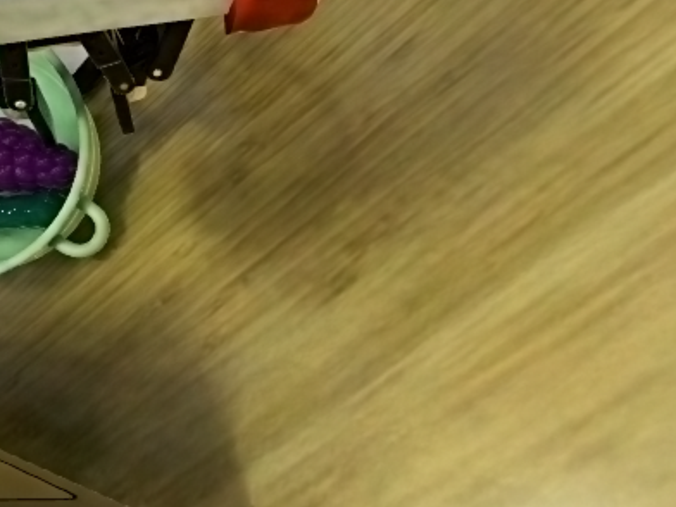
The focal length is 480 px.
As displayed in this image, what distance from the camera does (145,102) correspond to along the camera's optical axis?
1.008 feet

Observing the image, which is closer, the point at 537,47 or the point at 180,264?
the point at 537,47

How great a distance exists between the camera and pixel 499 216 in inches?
7.46

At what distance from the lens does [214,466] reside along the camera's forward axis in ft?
0.625

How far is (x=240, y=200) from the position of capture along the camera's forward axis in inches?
9.45

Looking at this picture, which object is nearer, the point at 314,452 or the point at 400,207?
the point at 314,452

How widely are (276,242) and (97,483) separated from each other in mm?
139

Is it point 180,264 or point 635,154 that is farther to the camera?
point 180,264

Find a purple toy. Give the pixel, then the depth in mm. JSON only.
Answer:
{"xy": [7, 162], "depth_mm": 244}

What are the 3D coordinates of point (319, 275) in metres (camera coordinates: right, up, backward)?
(-0.011, -0.009, -0.207)

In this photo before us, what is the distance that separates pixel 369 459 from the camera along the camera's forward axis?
0.172 meters

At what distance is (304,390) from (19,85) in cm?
19.1

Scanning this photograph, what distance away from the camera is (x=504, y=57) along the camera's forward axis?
215 mm

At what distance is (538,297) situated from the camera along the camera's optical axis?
6.86 inches

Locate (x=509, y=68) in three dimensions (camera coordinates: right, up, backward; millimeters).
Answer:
(67, 78, -212)

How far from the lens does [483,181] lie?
0.646ft

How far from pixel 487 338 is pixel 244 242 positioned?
11.5 centimetres

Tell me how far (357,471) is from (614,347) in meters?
0.090
